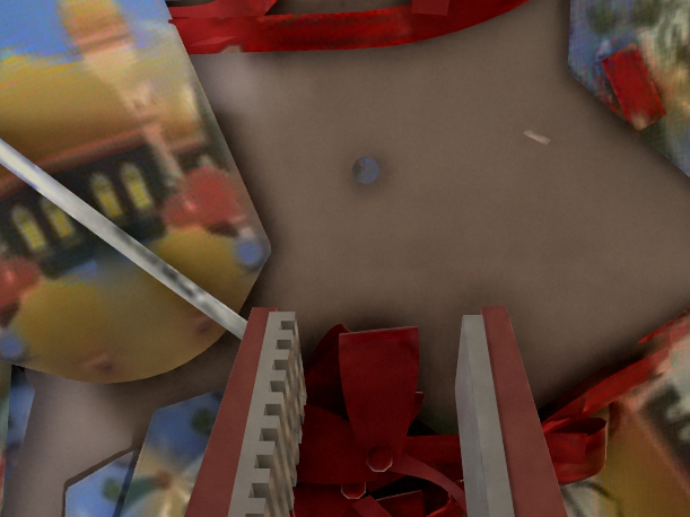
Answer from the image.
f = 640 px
Left or right: which way must the jaws travel to line up with the twist tie?
A: left B: right

A

Along the gripper's forward direction, how far do the fingertips have left to pixel [584, 208]?
A: 1.0cm B: 3.2cm C: 1.8cm D: 0.5cm

B

In a straight line, how far is the red ribbon snippet from the fingertips?
A: 6.5cm B: 3.3cm C: 1.6cm D: 13.1cm

A

What's the approach distance from the fingertips to the twist tie?
A: 2.2cm B: 1.1cm

A

what's the forward distance to pixel [527, 70] from the fingertips along the tool axis
A: 4.3cm B: 7.9cm

A

In which lateral direction, left or right, does pixel [584, 208] sit relative to the gripper?
A: left B: right

B

In this picture, pixel [527, 70] is left of the gripper or right?
A: left B: right

B

